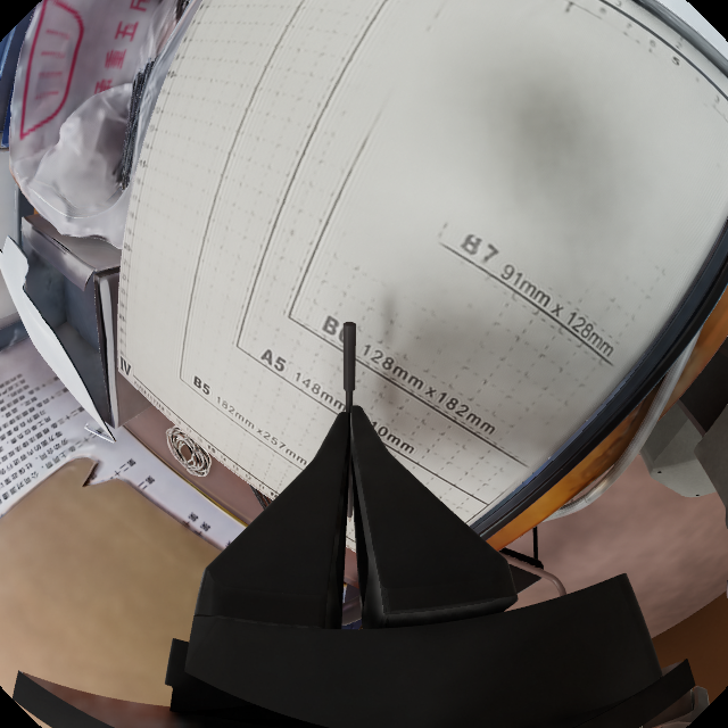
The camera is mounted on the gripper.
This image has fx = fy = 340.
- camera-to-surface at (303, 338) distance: 13.5 cm
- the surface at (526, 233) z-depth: 9.2 cm
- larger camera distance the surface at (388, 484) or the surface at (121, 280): the surface at (121, 280)
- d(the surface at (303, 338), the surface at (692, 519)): 172.9 cm
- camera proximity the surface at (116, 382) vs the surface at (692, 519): the surface at (116, 382)
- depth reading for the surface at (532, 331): 10.3 cm
